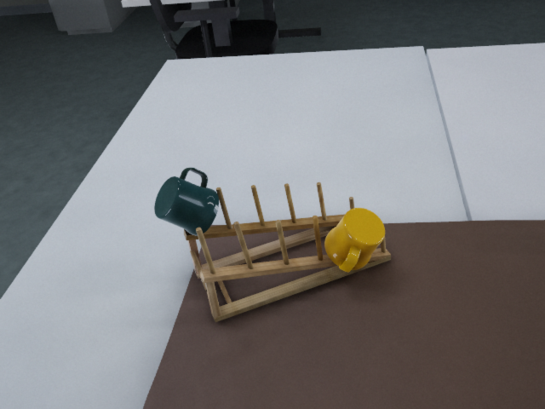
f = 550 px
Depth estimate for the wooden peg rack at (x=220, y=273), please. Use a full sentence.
The camera's distance to the wooden peg rack at (x=220, y=273) comes out to 78.1cm.
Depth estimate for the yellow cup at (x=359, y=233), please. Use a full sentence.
The camera's distance to the yellow cup at (x=359, y=233) comes out to 80.0cm.
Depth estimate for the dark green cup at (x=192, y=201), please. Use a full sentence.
The camera's distance to the dark green cup at (x=192, y=201) comes out to 79.9cm.
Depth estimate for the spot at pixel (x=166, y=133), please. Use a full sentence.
The camera's distance to the spot at pixel (x=166, y=133) comes out to 132.7cm.
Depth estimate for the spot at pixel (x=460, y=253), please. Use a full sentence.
The camera's distance to the spot at pixel (x=460, y=253) comes out to 88.6cm.
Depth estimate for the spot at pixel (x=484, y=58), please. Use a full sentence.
The camera's distance to the spot at pixel (x=484, y=58) comes out to 146.2cm.
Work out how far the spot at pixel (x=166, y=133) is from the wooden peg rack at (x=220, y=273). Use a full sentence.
Going straight from the spot at pixel (x=166, y=133) to the wooden peg rack at (x=220, y=273) covers 63.5cm.
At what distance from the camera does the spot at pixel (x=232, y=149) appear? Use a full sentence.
Looking through the camera, the spot at pixel (x=232, y=149) is about 123.2cm away.
